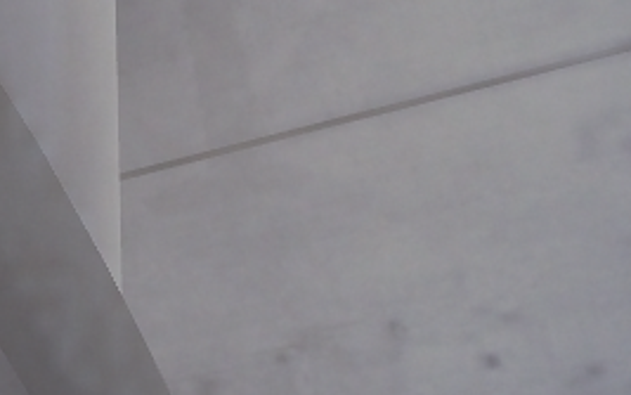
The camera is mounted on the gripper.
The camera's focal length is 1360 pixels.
Q1. How far are the point at 150,13 and the point at 315,308 from each other (millimetres)?
A1. 83

Q2. how far the point at 490,39 from the point at 237,36
Measure in millimetres.
A2. 54

Q3. Between the point at 506,254 and the point at 228,55, how far is it (millimetres)?
A3. 81

Q4. distance from camera to the point at 490,39 (millimetres)?
A4. 295

Q5. Report the depth value at the point at 228,55. Measure in millimetres.
A5. 291

